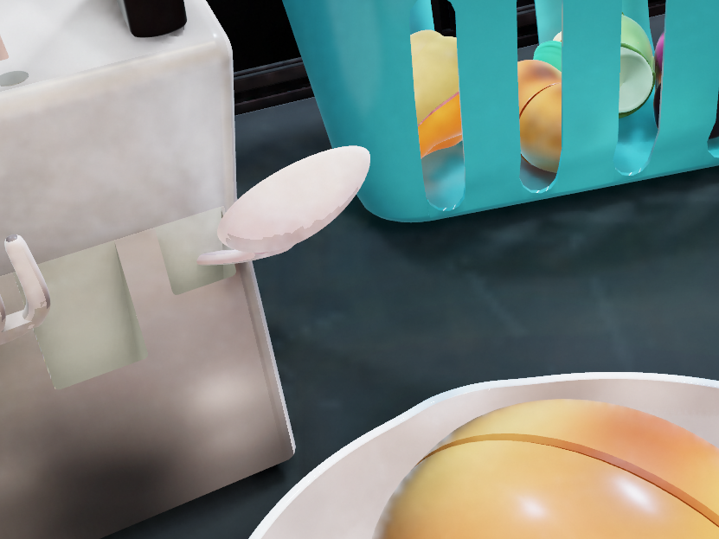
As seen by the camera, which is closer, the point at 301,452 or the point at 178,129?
the point at 178,129

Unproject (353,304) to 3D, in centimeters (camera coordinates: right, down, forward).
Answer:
(-0.2, 1.1, 27.7)

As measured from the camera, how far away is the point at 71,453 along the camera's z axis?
181 millimetres

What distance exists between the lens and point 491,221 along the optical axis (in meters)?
0.32

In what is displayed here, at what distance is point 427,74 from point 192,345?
19.8cm

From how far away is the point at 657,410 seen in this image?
16.5 centimetres

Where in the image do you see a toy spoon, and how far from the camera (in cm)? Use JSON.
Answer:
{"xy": [307, 195], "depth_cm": 13.3}

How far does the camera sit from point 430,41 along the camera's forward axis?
0.36 metres

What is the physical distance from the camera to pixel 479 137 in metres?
0.29

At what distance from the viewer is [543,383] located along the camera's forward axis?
0.17 meters

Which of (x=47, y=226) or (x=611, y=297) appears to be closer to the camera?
(x=47, y=226)

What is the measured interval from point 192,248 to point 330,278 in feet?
0.38

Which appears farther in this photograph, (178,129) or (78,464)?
(78,464)

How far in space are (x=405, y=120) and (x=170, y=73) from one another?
0.15 m

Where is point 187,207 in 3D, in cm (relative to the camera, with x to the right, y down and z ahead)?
(-3.3, -1.2, 17.2)

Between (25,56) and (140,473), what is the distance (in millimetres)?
91

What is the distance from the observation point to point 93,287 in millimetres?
178

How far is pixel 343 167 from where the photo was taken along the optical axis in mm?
133
